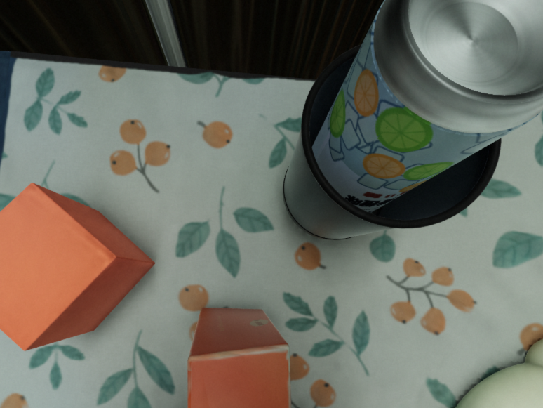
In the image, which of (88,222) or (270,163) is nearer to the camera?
(88,222)

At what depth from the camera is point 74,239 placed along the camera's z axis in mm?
130

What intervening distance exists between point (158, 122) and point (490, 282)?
0.985 ft

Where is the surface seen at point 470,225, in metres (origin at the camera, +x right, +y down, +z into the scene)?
(0.157, 0.024, 0.232)

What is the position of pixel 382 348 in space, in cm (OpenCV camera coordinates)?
(8.4, 11.6, 19.5)

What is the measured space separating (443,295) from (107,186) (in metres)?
0.285

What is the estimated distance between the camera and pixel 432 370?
194 millimetres

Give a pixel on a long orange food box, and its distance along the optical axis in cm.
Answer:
(238, 379), 10.5 cm

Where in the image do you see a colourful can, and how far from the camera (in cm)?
[444,36], 9.4 cm

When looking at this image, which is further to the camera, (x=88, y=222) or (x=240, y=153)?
(x=240, y=153)

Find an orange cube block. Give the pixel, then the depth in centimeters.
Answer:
[55,260], 12.5 centimeters

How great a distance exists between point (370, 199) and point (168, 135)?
0.558 feet

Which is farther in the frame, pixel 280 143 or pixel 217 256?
pixel 280 143

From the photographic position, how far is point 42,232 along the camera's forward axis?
12.9 cm

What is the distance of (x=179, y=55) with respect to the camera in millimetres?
637

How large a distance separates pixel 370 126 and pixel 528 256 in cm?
22.5

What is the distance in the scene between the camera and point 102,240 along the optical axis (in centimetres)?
13.8

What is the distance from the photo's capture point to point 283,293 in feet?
0.649

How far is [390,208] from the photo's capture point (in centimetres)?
20.5

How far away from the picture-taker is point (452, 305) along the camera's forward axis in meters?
0.211
